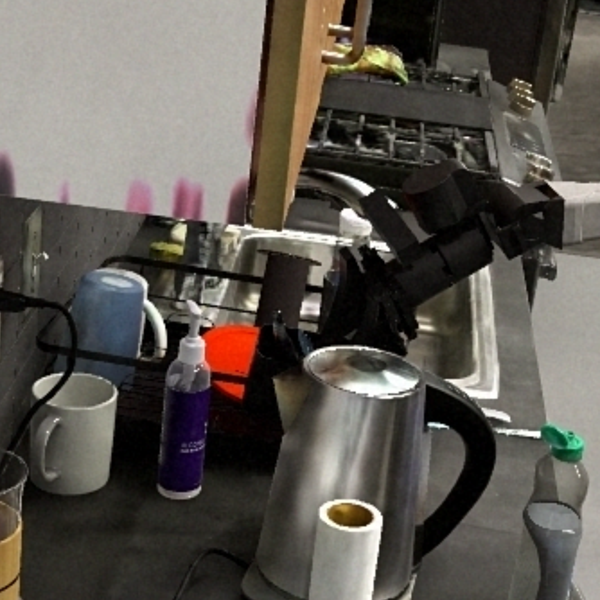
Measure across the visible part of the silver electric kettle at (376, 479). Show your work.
True size ≈ 21.0 cm
Edge pixels: (275, 470), (482, 490)
Size in the image = √((482 − 275)² + (490 − 470)²) = 208 px
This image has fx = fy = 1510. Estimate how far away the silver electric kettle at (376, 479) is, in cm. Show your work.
Depth = focal length × true size ÷ size in the image = 1510 × 21.0 ÷ 208 = 152.5 cm
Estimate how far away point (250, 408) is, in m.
1.665
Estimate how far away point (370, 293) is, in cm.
153.0
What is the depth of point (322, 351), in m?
1.464
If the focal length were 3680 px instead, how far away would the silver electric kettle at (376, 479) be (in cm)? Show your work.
Depth = focal length × true size ÷ size in the image = 3680 × 21.0 ÷ 208 = 371.5 cm
